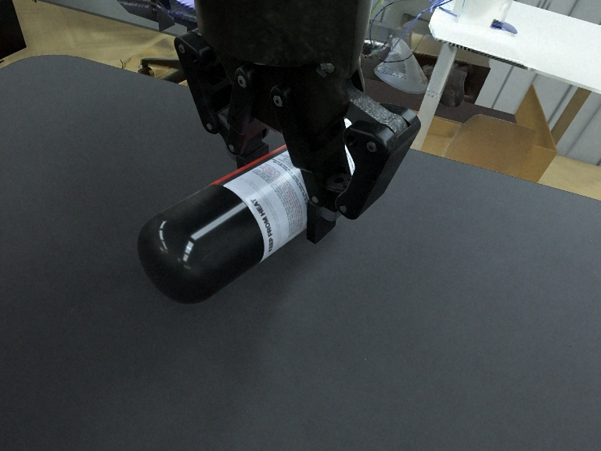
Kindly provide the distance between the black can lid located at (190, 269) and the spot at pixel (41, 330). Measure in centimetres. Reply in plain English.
About 11.9 cm, straight-line.
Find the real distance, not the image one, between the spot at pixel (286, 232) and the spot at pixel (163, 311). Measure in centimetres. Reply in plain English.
Roughly 9.9 cm.
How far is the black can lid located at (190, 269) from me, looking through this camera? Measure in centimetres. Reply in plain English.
The camera is 19.6 cm from the black can lid located at (190, 269).
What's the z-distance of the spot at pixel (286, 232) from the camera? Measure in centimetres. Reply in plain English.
The depth is 23.7 cm.
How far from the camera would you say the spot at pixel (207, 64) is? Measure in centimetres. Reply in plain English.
22.5 cm.
